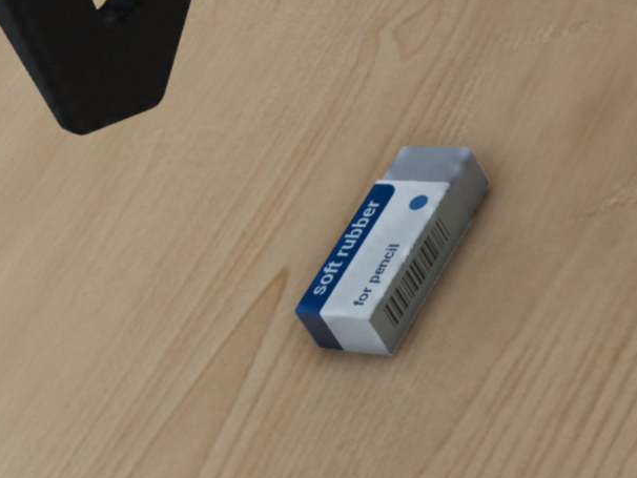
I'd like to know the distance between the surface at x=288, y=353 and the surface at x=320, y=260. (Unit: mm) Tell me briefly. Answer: It comes to 25 mm.
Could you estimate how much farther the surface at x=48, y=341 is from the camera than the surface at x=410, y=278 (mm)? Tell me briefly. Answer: It's 52 mm deeper.
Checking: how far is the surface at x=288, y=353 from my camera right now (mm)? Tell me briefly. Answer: Its depth is about 352 mm.
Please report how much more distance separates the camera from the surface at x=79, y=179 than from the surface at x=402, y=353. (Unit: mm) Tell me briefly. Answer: 97 mm farther.
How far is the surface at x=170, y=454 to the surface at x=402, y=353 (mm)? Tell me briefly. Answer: Close to 48 mm.
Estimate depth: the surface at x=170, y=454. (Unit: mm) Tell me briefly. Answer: About 348 mm from the camera.
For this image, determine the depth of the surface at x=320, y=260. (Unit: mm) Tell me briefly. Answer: It's roughly 369 mm from the lens.
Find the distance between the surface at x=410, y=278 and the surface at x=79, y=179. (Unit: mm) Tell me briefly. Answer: I get 120 mm.
